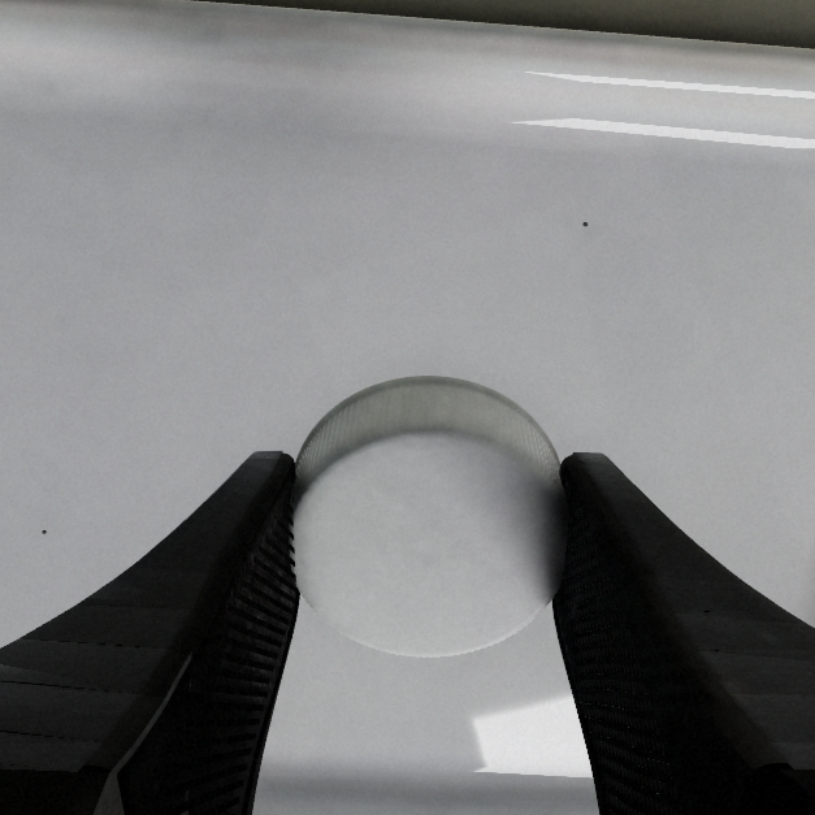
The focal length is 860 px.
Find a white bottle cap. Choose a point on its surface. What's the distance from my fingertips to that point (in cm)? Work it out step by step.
Where the fingertips would meet: at (427, 510), depth: about 12.5 cm
White bottle cap: at (449, 459), depth: about 11.1 cm
Forward = object depth - fingertip depth = 11.1 - 12.5 = -1.4 cm
Right of the fingertips: about 0.2 cm
Down from the fingertips: about -0.9 cm
Straight-line distance = sqrt(forward^2 + right^2 + down^2) = sqrt((-1.4)^2 + 0.2^2 + (-0.9)^2) = 1.7 cm
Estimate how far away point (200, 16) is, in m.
0.147
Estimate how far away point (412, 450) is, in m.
0.110
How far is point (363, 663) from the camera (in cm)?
20.6
